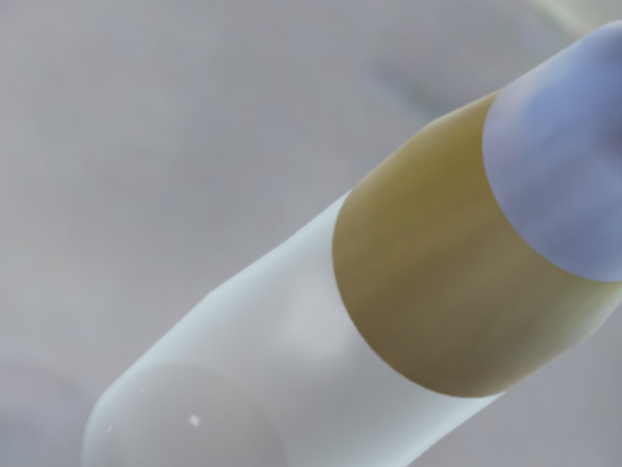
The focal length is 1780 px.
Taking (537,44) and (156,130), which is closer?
(156,130)

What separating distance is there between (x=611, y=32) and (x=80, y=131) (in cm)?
26.3

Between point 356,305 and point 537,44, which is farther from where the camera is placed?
point 537,44

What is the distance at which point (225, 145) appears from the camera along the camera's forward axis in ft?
1.932

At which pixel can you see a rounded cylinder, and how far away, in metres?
[395, 294], 0.374 metres

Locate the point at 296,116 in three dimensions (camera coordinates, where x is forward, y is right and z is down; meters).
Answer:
(0.608, -0.005, -0.040)

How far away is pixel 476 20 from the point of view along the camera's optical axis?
66.5cm

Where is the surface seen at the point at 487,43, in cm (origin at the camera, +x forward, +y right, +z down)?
(66.2, 6.6, -7.1)

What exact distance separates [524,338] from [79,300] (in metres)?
0.208

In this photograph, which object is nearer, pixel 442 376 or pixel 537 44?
pixel 442 376

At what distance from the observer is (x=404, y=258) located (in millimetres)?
368

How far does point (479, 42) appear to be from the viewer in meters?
0.661

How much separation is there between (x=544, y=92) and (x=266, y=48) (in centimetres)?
28.3

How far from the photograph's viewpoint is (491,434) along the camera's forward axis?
59.0 cm

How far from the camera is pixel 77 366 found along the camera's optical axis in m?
0.531

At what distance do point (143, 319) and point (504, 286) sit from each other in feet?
0.697

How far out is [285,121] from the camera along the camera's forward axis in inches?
23.80

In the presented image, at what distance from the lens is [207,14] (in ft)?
1.995
